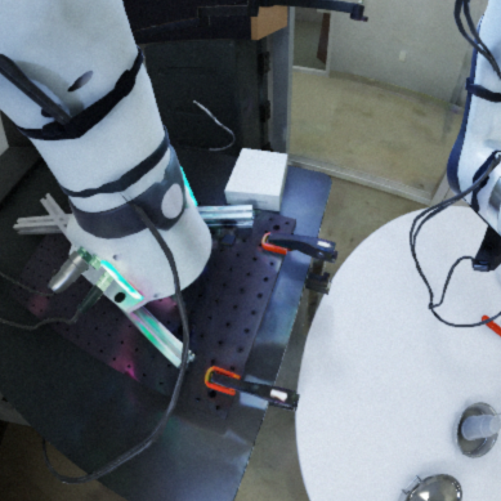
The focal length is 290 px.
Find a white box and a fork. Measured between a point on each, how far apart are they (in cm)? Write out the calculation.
White box: pixel (251, 171), depth ≈ 46.6 cm
Fork: pixel (500, 331), depth ≈ 43.2 cm
Offset in the image plane ≈ 57.3 cm
Depth offset = 46.6 - 43.2 = 3.4 cm
Straight-line distance = √(offset in the image plane² + depth offset²) = √(57.3² + 3.4²) = 57.4 cm
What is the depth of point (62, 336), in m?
0.34
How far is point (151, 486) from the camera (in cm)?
23.0
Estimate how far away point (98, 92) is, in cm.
13.1
